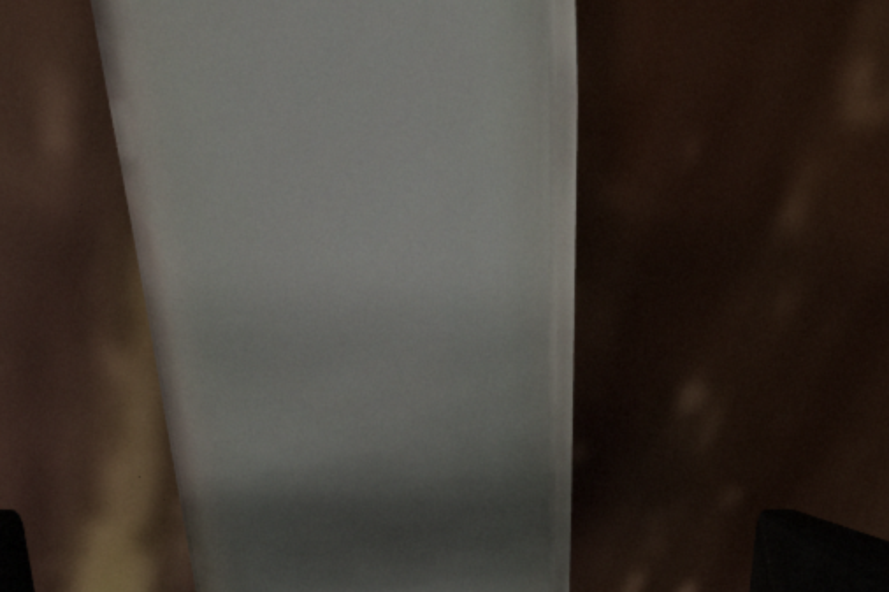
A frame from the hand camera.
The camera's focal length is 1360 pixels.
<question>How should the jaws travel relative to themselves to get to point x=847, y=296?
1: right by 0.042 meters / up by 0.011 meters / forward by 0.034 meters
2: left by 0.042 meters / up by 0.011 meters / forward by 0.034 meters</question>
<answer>1</answer>
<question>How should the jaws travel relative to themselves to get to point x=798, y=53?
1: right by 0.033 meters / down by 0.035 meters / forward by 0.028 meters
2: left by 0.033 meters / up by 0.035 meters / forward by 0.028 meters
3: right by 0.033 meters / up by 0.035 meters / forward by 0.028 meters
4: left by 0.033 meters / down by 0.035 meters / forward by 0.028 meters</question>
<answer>3</answer>
